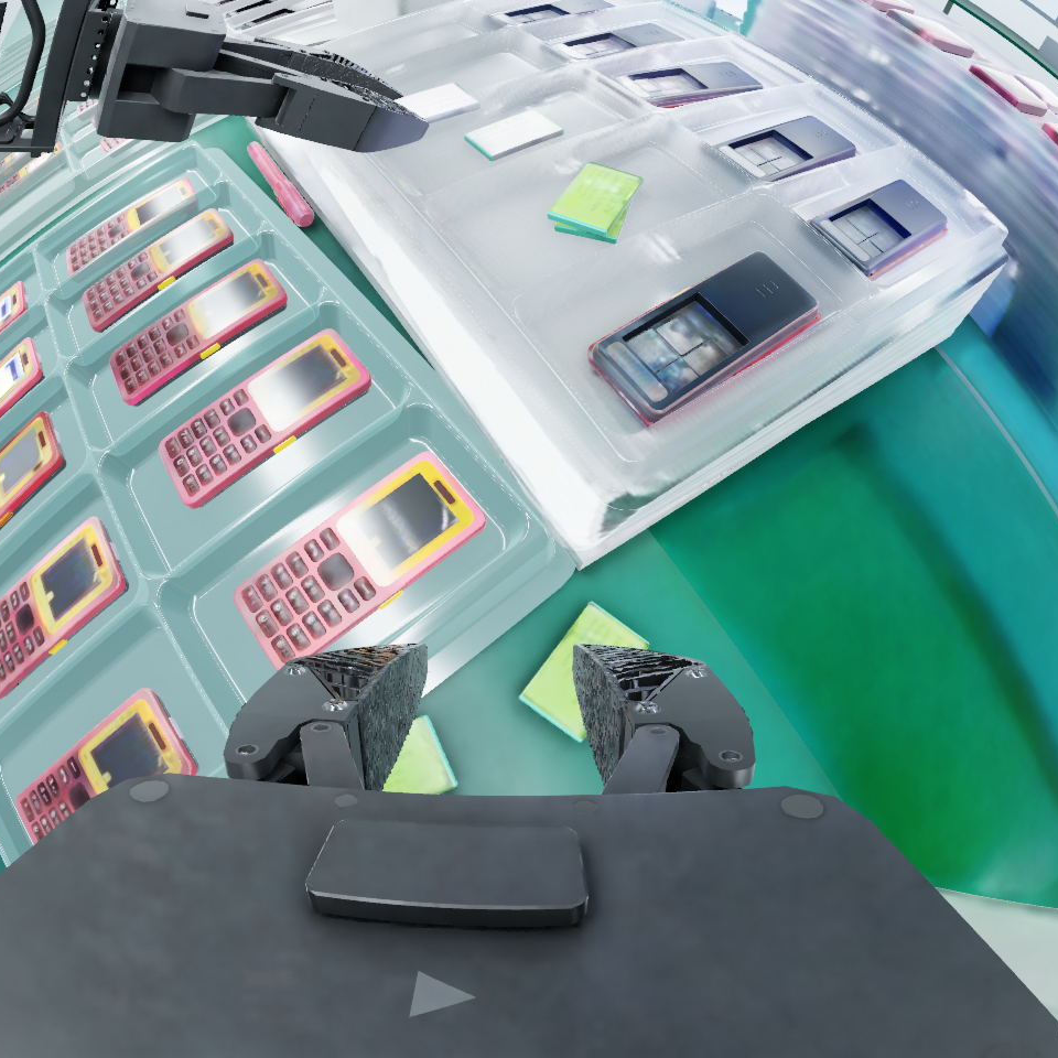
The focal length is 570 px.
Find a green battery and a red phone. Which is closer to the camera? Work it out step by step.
Green battery: at (593, 198), depth ~ 27.5 cm
Red phone: at (300, 594), depth ~ 24.5 cm
Comparison: 24.5 < 27.5
Closer: red phone
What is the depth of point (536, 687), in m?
0.25
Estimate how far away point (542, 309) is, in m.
0.26
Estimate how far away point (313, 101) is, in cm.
19.5
